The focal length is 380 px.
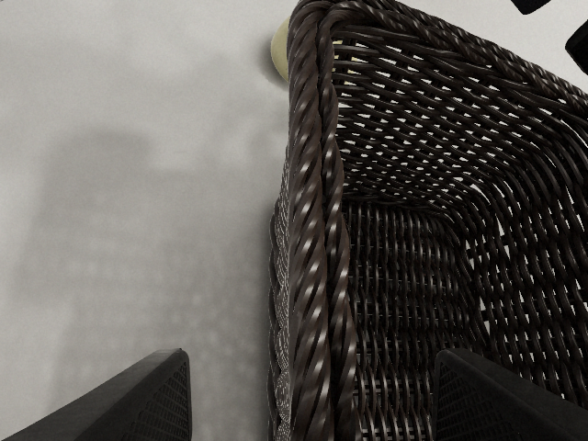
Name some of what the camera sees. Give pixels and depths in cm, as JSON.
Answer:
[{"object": "dark brown woven basket", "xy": [301, 306], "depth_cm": 8.5}]

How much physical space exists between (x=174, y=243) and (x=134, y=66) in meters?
0.116

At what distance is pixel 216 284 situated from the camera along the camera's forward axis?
193mm

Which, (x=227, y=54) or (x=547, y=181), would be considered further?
(x=227, y=54)

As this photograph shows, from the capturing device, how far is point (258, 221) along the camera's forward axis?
0.712ft

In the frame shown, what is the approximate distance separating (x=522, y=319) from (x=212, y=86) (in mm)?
229

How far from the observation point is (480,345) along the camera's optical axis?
223mm

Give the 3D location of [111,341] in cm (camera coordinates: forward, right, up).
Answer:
(16.6, -7.9, -5.2)

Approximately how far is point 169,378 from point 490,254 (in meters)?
0.222

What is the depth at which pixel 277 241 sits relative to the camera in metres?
0.199

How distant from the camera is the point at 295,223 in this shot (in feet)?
0.310

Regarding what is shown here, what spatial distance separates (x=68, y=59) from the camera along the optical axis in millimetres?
217

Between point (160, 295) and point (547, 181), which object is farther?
point (547, 181)

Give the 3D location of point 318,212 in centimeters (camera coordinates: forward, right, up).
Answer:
(9.7, 0.6, 0.2)

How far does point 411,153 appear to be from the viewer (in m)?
0.218

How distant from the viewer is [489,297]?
0.749ft

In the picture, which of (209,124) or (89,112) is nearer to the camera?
(89,112)

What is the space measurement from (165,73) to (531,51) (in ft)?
1.385
